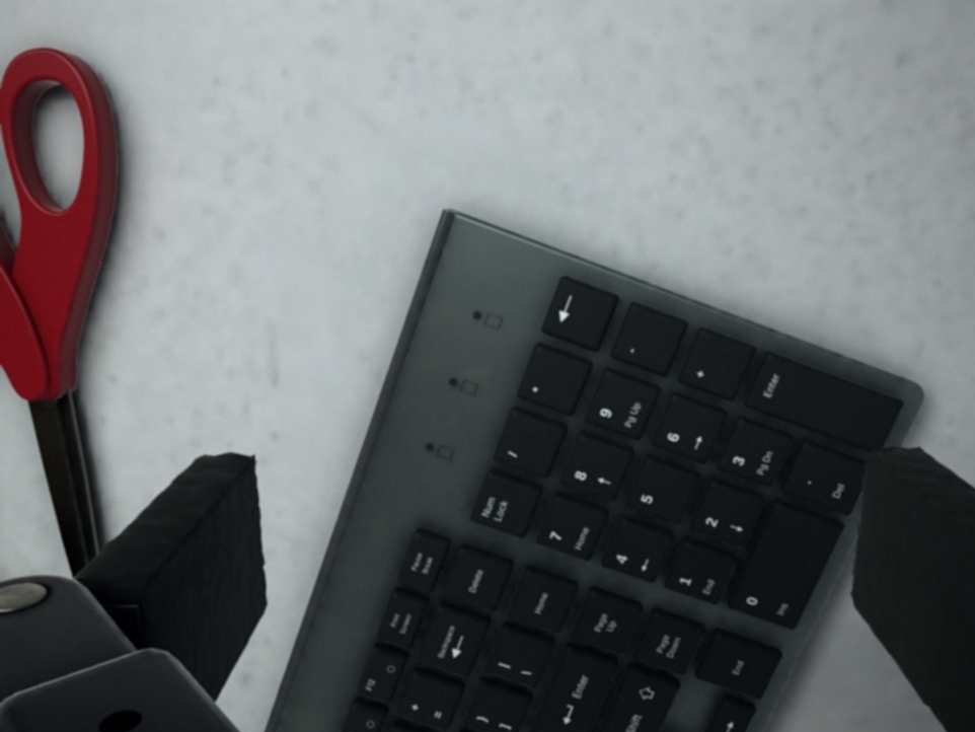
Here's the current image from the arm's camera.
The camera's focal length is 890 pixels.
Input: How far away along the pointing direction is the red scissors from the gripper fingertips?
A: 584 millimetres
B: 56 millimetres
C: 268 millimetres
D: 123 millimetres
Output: D
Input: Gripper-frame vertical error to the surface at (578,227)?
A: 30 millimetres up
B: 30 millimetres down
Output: A
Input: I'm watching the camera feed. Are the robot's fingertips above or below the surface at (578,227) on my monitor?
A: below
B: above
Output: A
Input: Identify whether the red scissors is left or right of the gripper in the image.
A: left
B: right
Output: A
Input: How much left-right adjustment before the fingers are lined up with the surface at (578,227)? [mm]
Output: 11 millimetres right
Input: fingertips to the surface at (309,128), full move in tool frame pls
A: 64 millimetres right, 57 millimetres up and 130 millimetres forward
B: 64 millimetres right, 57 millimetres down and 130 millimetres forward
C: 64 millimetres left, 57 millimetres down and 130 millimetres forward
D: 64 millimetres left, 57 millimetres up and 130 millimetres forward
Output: D
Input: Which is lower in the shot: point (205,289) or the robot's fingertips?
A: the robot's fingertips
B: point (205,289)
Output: A
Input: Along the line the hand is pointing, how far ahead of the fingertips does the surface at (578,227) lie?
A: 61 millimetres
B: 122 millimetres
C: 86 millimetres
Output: B
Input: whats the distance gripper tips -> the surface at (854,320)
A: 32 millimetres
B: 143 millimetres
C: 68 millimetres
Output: B
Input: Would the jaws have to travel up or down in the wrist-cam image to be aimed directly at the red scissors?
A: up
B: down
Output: A
